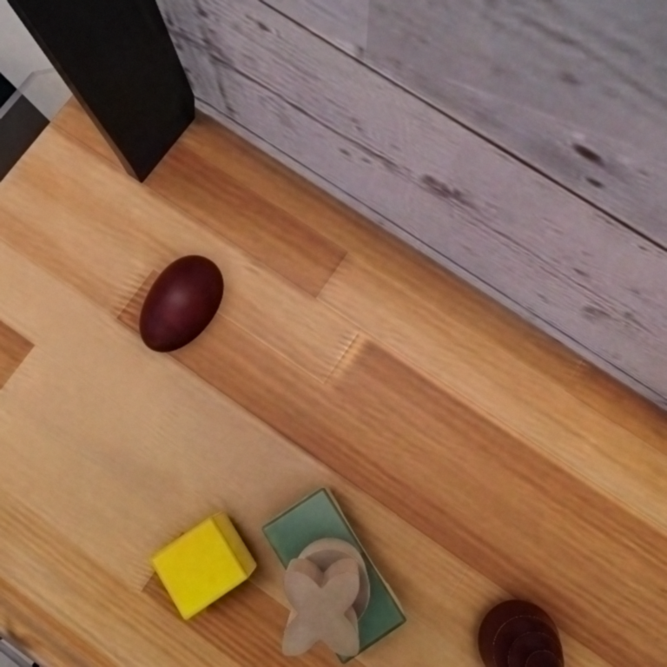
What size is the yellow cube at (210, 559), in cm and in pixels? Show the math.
Actual size ≈ 3.7 cm
Edges: (166, 589), (241, 540)
Size in the image = √((241 - 166)² + (589 - 540)²) = 90 px
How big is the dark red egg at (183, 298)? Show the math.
Actual size ≈ 5.0 cm
Edges: (150, 349), (210, 259)
Size in the image = √((210 - 150)² + (349 - 259)²) = 108 px
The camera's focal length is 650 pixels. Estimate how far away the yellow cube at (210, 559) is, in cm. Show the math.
Depth = focal length × actual size / size in the image = 650 × 3.7 / 90 = 26.7 cm
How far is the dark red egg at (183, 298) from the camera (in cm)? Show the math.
Depth = focal length × actual size / size in the image = 650 × 5.0 / 108 = 30.1 cm
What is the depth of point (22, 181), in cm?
32.1
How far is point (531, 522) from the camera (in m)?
0.29
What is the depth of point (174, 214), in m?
0.32
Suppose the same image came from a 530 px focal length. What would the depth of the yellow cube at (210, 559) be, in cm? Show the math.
Depth = focal length × actual size / size in the image = 530 × 3.7 / 90 = 21.8 cm
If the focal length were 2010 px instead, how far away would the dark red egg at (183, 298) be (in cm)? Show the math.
Depth = focal length × actual size / size in the image = 2010 × 5.0 / 108 = 93.1 cm
